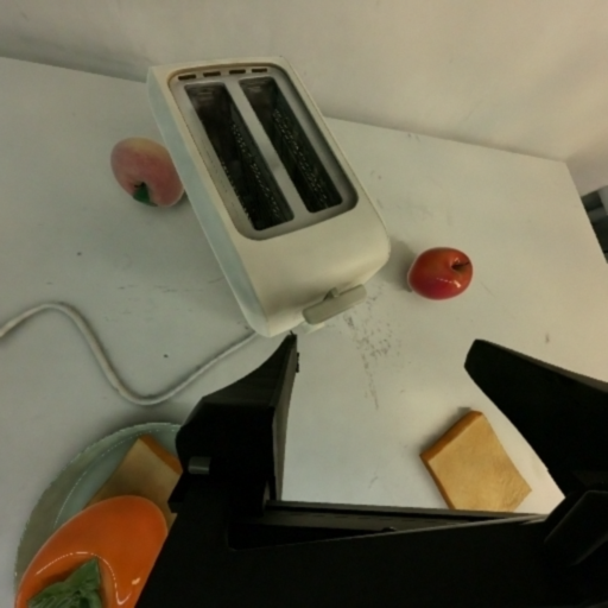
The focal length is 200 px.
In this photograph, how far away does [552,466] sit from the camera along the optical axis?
76 mm

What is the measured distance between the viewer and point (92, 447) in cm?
19.6

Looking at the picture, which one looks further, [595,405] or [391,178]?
[391,178]

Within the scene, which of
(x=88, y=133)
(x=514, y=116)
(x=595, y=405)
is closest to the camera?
(x=595, y=405)

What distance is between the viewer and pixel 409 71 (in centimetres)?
33.2

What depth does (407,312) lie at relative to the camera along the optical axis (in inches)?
12.52

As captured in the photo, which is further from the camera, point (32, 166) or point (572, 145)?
point (572, 145)

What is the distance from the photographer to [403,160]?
1.302ft

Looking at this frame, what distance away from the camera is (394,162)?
0.392 m

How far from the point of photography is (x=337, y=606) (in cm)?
2.8

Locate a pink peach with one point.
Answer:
[140,158]

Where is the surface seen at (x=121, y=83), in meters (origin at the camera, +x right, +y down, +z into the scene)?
(-0.302, -0.366, 0.326)

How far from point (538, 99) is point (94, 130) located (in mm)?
776

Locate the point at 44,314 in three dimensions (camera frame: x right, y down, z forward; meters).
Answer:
(-0.309, 0.012, 0.233)

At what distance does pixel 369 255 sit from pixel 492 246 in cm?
41.0

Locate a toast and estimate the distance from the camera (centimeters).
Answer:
(481, 480), 26.0 centimeters

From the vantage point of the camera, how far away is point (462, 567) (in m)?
0.028

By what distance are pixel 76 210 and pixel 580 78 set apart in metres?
0.841

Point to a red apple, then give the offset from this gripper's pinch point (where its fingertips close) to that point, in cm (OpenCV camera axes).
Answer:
[445, 271], offset (14.2, -7.1, 14.4)

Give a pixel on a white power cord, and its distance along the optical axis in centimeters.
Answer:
[124, 391], 22.5 centimeters

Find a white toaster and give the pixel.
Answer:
(249, 139)

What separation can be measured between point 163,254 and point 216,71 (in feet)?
0.683
